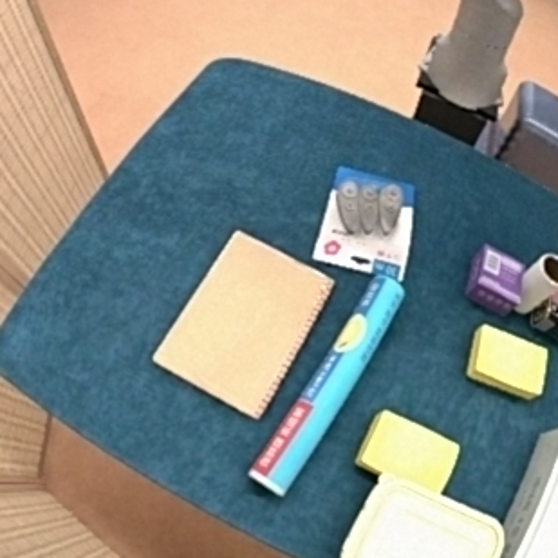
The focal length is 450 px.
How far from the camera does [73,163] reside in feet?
3.70

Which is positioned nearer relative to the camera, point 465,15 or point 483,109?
point 465,15

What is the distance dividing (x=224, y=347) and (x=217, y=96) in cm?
46.2

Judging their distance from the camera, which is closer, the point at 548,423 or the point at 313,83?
the point at 548,423

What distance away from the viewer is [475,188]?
69.7 centimetres

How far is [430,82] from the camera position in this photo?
792 mm

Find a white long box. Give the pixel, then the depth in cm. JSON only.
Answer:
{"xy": [551, 515], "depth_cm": 42.2}

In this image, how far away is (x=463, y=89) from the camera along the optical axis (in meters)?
0.75

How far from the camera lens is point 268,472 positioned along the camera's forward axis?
1.474 ft

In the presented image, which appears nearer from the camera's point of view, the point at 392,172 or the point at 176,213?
the point at 176,213

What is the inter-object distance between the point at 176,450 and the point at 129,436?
6.1cm

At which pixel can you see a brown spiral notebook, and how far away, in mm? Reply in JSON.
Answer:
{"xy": [246, 315], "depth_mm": 562}

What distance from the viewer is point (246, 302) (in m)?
0.57

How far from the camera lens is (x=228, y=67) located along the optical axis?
789 millimetres

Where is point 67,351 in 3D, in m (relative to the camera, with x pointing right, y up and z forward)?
(-0.275, -0.093, 0.534)

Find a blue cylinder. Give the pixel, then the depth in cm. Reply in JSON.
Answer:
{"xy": [311, 421], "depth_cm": 47.7}

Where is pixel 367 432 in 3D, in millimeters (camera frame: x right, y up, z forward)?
(112, -182, 516)

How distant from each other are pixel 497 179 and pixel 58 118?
1007 millimetres

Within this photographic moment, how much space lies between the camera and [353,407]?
0.53 meters

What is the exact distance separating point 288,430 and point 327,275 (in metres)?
0.22
